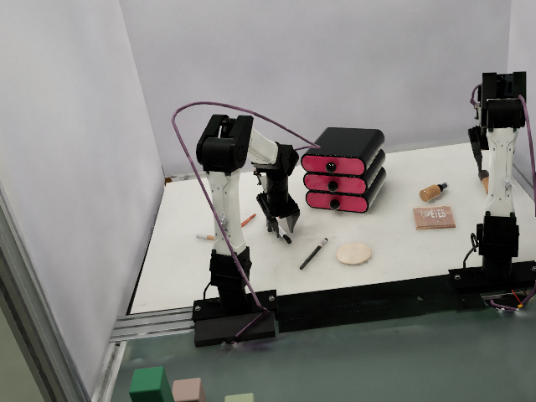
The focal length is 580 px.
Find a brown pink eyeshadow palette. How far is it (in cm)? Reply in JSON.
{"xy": [440, 213], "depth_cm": 161.8}
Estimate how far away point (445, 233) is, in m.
1.552
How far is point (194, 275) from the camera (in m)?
1.549
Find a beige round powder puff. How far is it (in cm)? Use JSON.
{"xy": [357, 250], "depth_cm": 152.1}
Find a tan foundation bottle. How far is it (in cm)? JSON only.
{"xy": [435, 190], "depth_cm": 169.2}
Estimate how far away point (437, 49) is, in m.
1.878
